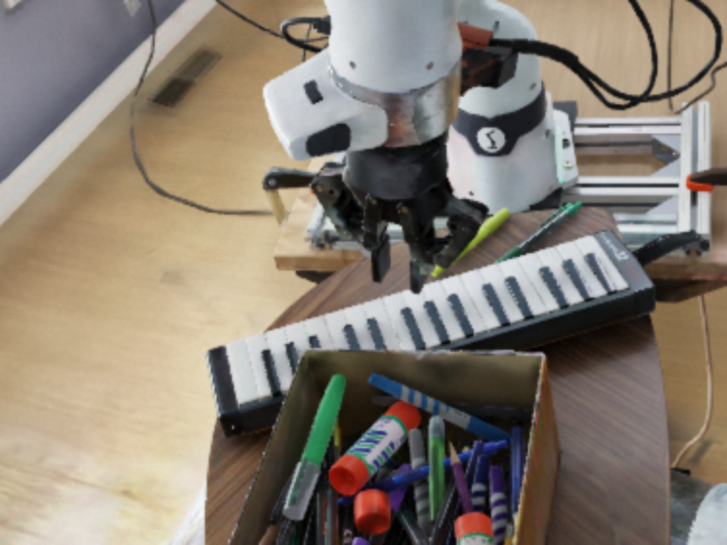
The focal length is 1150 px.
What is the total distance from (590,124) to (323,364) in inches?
30.52

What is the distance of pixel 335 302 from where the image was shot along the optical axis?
3.744 ft

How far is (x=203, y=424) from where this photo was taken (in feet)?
7.74

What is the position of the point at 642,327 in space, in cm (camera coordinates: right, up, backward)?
(25.1, -4.9, -104.2)

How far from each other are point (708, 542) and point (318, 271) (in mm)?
604

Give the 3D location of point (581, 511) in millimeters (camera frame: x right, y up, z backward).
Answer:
(169, -186, -902)

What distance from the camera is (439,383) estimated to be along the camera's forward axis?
0.93 metres

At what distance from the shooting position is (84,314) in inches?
105.59

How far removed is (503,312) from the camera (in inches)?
40.30

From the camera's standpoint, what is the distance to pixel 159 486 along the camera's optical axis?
2253mm

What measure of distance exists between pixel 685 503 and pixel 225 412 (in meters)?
0.77

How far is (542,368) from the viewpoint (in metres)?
0.87

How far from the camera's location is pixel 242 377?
1.02m

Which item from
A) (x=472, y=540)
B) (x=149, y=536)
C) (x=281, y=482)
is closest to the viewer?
(x=472, y=540)

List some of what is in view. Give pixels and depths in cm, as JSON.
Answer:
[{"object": "glue stick", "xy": [376, 447], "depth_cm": 88.0}, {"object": "green highlighter", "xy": [292, 499], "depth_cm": 85.1}]

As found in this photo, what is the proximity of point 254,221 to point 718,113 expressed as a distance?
4.782 feet

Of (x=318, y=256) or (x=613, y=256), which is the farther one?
(x=318, y=256)

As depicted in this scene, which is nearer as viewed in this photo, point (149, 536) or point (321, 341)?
point (321, 341)
